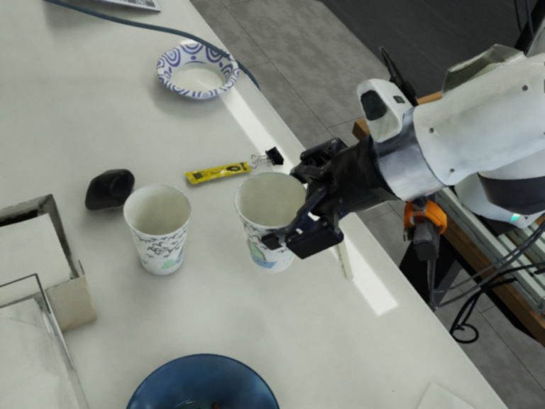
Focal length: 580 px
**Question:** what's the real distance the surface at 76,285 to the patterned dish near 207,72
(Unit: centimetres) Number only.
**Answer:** 56.0

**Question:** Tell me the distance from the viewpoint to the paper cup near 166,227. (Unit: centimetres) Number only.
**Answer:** 84.2

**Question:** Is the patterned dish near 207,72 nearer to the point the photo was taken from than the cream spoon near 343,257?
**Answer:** no

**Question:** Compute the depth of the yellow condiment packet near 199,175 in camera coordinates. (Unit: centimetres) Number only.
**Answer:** 94.6

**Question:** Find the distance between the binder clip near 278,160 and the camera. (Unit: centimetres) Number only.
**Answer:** 97.7

